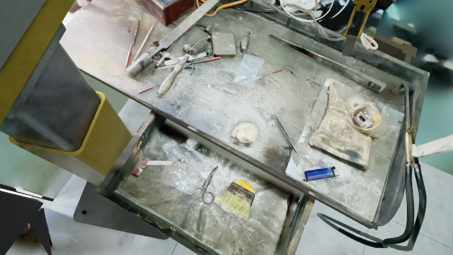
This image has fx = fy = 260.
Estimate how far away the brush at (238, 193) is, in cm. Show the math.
Actual span ≈ 9.2 cm
Opposite edges: (229, 212), (245, 180)
Apparent span = sqrt((245 - 229)^2 + (212 - 180)^2) = 36 px
Depth = focal length * actual span / apparent span = 260 * 9.2 / 36 = 66.4 cm
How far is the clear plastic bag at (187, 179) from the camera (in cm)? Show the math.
Actual span ≈ 9.8 cm
Opposite edges: (168, 171), (201, 185)
Apparent span = sqrt((201 - 168)^2 + (185 - 171)^2) = 36 px
Depth = focal length * actual span / apparent span = 260 * 9.8 / 36 = 70.8 cm
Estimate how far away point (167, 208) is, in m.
0.668
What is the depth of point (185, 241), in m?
0.594
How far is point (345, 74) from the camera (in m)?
0.738
